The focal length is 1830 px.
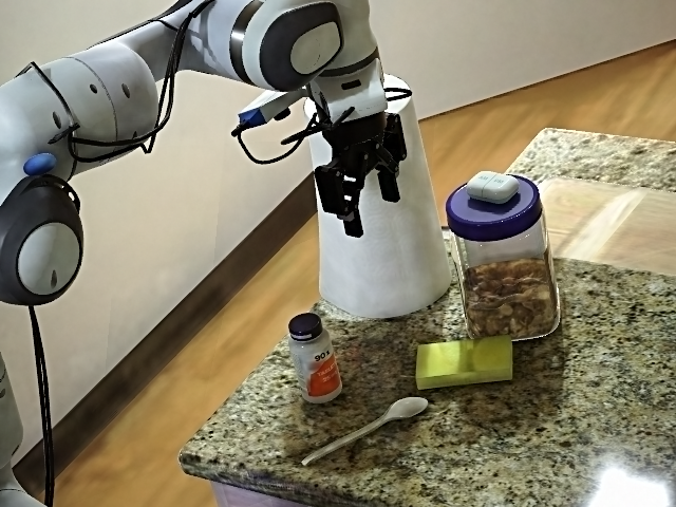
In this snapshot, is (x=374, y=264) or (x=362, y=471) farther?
(x=374, y=264)

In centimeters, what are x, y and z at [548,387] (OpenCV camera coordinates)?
(24.6, 15.6, 214.1)

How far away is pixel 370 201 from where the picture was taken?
2.227 meters

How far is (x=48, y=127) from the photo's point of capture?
1696 millimetres

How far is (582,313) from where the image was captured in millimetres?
2249

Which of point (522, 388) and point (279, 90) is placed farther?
point (522, 388)

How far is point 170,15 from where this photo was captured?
6.402ft

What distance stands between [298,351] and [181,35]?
0.439 m

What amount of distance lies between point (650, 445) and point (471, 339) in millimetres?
288

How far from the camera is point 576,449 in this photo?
6.685 ft

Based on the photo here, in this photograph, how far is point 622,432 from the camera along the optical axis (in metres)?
2.045

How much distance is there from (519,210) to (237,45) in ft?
1.409

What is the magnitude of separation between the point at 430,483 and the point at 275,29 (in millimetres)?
537

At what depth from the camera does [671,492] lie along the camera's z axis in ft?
6.388

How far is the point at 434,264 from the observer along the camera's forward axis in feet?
7.586

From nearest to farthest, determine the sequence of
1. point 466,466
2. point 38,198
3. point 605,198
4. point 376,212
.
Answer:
point 38,198
point 466,466
point 376,212
point 605,198

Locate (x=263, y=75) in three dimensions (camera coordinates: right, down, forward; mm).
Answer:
(-77, -185, 1902)
